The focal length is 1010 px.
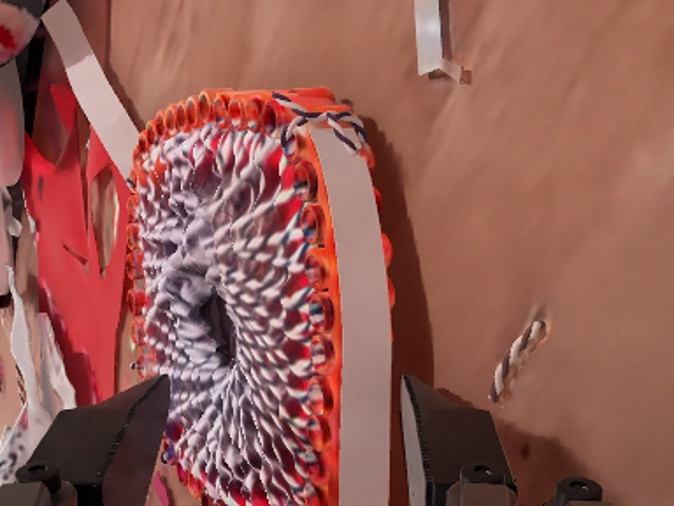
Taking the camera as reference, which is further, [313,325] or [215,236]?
[215,236]

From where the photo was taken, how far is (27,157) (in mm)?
454

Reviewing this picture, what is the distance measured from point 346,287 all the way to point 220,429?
75 mm

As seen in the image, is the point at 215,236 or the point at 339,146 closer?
the point at 339,146

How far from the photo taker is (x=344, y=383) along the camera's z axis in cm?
20.2

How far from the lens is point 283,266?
21.5 cm

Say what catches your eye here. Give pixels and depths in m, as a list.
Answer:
- crumpled white tissue (57, 380): 0.433 m
- rounded woven block (234, 187): 0.231 m

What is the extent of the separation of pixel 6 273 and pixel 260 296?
0.314m

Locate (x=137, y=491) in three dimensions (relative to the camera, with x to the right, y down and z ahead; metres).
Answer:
(-0.034, 0.041, 0.174)

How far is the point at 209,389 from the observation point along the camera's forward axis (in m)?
0.262

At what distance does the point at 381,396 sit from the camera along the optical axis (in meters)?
0.206

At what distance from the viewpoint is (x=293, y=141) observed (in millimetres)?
210

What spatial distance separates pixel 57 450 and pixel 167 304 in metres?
0.123

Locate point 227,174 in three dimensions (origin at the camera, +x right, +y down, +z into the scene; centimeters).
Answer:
(-2.5, -1.8, 23.3)

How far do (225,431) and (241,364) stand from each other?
26mm

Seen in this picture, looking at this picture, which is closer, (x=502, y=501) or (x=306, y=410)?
(x=502, y=501)

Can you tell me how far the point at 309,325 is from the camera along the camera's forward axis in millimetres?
210

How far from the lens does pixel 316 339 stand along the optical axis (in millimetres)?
204
